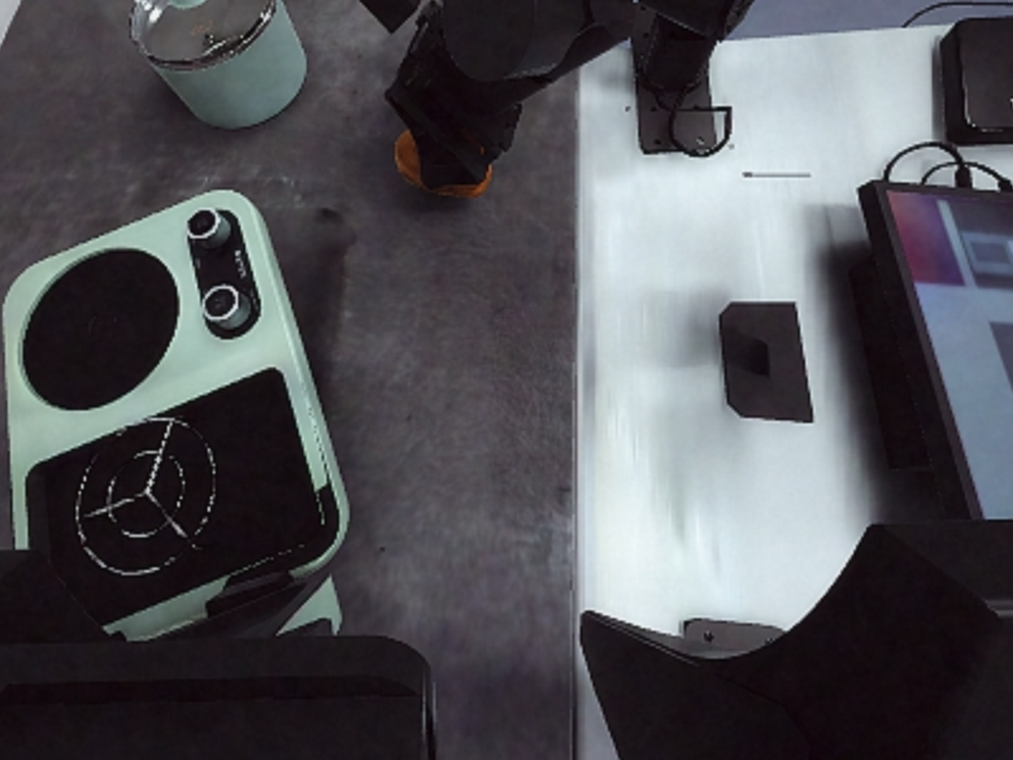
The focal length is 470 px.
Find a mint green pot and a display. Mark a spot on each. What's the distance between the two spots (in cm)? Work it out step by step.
Mint green pot: at (257, 79), depth: about 49.8 cm
Display: at (1009, 399), depth: about 30.9 cm
Gap across the image: about 65.2 cm
Depth gap = 49.8 - 30.9 = 18.9 cm
Straight-line distance = sqrt(gap across the image^2 + depth gap^2) = sqrt(65.2^2 + 18.9^2) = 67.9 cm
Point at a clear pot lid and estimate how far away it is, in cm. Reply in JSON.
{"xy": [196, 11], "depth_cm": 46.0}
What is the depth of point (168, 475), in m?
0.380
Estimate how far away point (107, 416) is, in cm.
39.3
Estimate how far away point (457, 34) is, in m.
0.242
